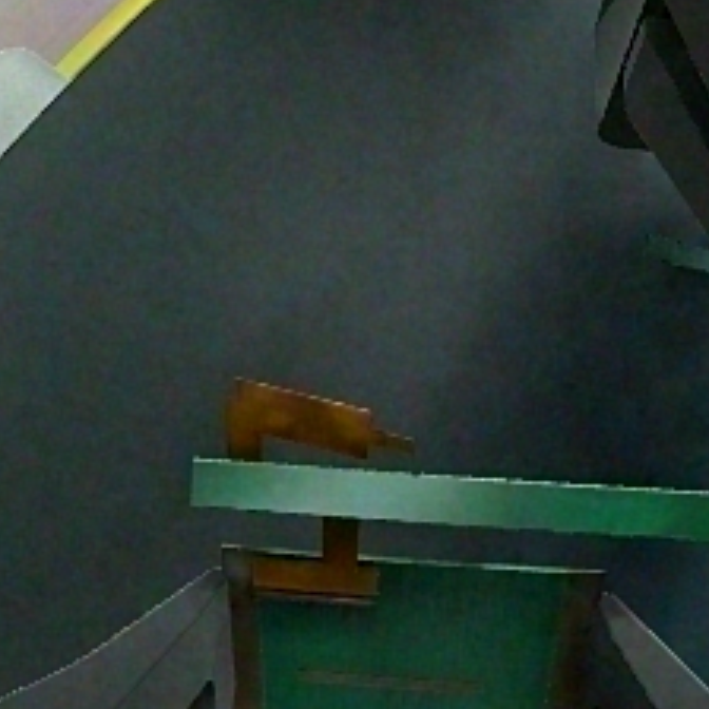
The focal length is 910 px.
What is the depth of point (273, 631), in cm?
11.1
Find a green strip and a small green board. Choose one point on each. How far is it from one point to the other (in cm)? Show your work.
Green strip: at (428, 495), depth: about 9.5 cm
Small green board: at (330, 650), depth: about 11.2 cm
Difference in the image plane: about 2.4 cm
Depth difference = 11.2 - 9.5 = 1.7 cm
Straight-line distance = sqrt(difference in the image plane^2 + depth difference^2) = sqrt(2.4^2 + 1.7^2) = 2.9 cm
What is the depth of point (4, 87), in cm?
77.5
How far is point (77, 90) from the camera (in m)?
0.187
